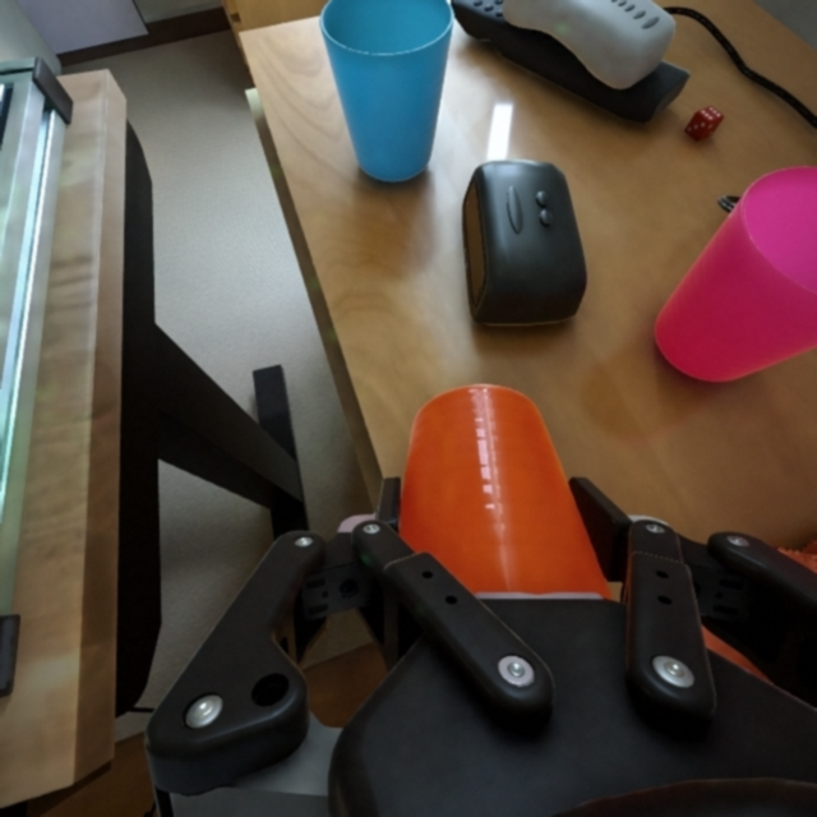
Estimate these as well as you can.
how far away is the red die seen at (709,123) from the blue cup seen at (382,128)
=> Around 9.7 inches.
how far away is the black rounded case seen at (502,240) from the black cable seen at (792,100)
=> Around 12.3 inches.
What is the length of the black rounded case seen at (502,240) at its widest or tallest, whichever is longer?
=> 4.1 inches.
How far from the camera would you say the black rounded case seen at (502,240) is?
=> Its depth is about 8.5 inches.
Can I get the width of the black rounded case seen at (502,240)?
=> Somewhere near 2.9 inches.
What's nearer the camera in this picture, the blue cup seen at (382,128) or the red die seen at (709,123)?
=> The blue cup is closest.
